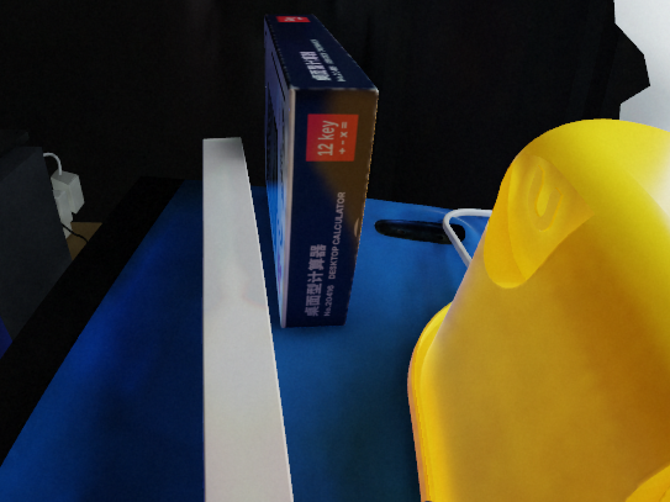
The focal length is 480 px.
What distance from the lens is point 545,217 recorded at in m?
0.161

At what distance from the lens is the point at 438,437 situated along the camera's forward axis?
20.0 cm

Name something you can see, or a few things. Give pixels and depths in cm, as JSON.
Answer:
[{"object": "calculator box", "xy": [317, 127], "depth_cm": 19.3}]

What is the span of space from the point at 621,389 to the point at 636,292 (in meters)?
0.025

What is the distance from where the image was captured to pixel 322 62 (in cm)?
21.4

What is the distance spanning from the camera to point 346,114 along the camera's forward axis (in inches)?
7.55

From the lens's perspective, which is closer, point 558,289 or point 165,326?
point 558,289

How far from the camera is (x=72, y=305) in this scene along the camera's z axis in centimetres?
25.8

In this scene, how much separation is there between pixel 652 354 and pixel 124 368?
0.750ft

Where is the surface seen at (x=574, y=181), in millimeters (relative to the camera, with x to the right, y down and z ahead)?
(80, -22, 146)

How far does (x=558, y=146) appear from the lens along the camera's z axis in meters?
0.165

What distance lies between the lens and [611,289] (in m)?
0.115

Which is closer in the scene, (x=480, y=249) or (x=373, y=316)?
(x=480, y=249)

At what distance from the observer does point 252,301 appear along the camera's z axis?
136 millimetres

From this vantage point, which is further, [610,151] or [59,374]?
[59,374]

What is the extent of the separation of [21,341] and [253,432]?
20.4 cm

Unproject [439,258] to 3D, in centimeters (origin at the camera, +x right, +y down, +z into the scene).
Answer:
(7.3, 0.5, 32.8)
